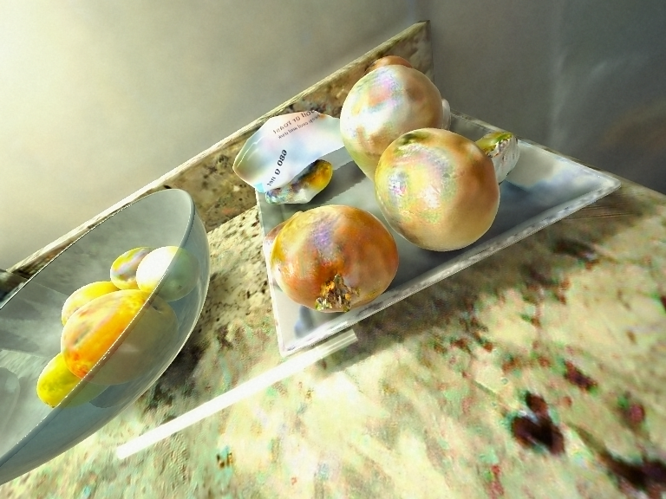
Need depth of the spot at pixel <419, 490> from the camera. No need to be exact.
13cm
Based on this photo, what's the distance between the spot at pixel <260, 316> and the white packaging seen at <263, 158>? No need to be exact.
17cm
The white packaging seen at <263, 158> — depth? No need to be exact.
27cm
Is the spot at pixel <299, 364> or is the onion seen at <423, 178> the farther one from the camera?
The spot at pixel <299, 364>
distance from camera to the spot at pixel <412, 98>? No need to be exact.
18cm
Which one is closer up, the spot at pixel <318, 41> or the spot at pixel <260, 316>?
The spot at pixel <260, 316>
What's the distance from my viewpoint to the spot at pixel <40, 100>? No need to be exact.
26cm
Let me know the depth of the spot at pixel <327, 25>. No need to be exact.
29cm
